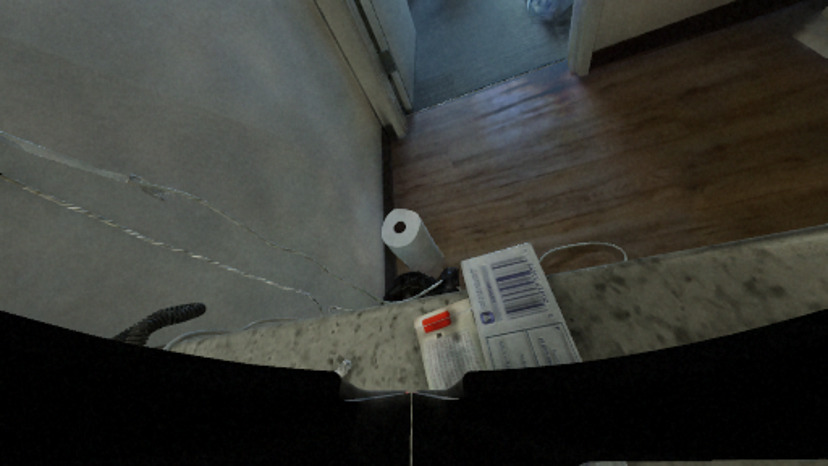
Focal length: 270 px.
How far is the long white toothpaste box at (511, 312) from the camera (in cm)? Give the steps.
Real span ≈ 3.4 cm
Edges: (475, 322), (556, 301)
Span in pixels = sqrt((556 - 475)^2 + (322 - 301)^2) = 84 px
Distance = focal length * real span / span in pixels = 270 * 3.4 / 84 = 10.9 cm
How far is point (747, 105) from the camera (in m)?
1.00
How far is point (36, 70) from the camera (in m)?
0.28
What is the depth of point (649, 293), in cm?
12.5
